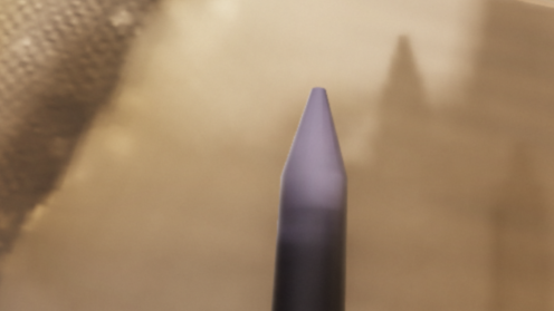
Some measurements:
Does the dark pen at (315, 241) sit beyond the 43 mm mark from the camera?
Yes

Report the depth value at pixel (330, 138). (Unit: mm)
102 mm

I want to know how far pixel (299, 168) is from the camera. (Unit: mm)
99 mm

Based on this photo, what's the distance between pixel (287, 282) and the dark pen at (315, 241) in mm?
6 mm

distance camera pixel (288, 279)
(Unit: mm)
96 mm

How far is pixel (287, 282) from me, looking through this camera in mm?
96 mm

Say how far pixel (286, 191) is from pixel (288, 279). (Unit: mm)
11 mm

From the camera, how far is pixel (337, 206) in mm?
98 mm

